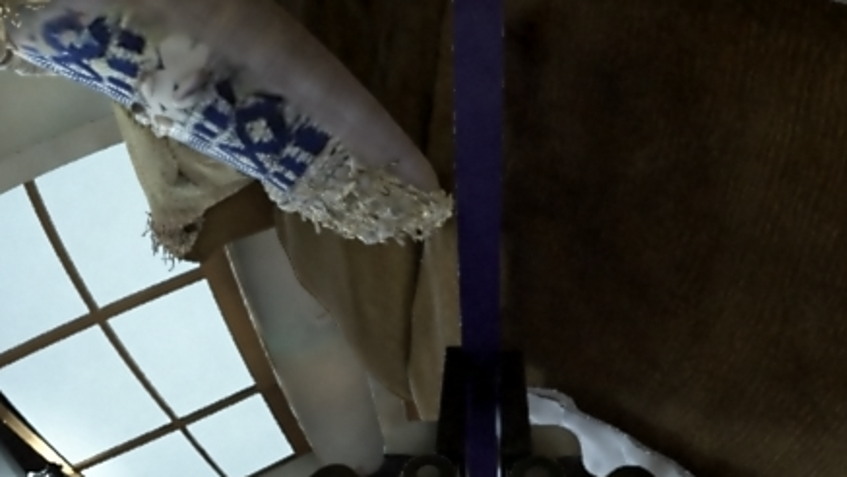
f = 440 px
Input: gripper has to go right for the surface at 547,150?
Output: yes
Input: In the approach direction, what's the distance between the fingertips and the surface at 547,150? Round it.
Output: approximately 13 cm
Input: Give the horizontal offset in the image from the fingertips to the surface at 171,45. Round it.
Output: left: 16 cm
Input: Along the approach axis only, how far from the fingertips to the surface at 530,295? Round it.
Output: approximately 13 cm
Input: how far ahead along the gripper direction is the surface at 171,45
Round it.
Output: approximately 10 cm
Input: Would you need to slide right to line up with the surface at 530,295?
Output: yes
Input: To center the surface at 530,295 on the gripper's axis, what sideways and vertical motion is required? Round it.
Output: right: 3 cm; down: 6 cm
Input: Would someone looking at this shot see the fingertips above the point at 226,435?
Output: yes
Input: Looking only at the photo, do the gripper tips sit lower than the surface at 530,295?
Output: yes
